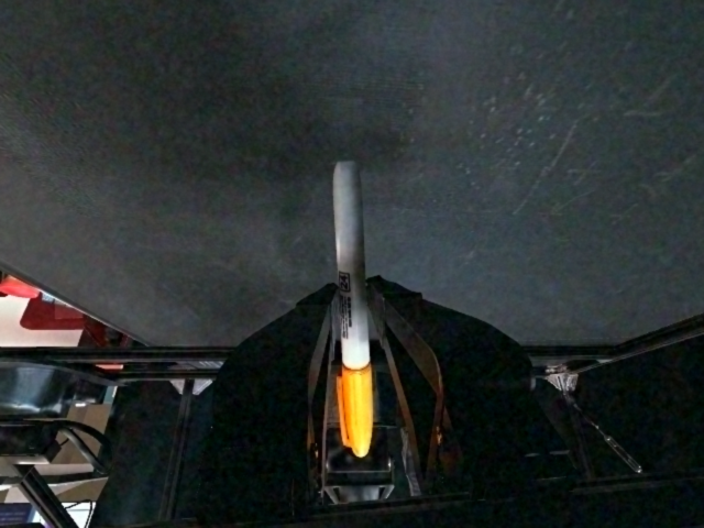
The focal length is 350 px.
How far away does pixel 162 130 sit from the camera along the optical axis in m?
0.171

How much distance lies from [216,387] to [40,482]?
743mm

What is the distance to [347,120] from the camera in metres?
0.168

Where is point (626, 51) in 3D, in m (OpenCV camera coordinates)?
(0.111, -0.086, 0.140)

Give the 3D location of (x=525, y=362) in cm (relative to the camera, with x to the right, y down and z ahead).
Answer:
(3.7, 2.1, 7.4)

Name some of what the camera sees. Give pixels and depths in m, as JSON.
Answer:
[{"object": "white pen", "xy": [354, 245], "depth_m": 0.135}]

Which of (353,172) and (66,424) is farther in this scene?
(66,424)

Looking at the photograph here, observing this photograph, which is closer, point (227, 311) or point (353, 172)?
point (353, 172)

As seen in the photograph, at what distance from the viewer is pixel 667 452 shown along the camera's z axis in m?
0.501

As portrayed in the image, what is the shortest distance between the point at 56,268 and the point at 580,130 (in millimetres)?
399

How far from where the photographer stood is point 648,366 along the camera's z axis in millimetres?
532

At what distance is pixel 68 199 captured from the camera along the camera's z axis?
0.218 m

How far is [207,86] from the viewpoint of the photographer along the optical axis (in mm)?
151

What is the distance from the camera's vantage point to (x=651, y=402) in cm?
52.6

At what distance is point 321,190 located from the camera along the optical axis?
21.4cm

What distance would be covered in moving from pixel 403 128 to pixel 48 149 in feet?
0.604

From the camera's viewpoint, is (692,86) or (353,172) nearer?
(353,172)

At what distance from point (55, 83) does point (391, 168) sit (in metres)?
0.159
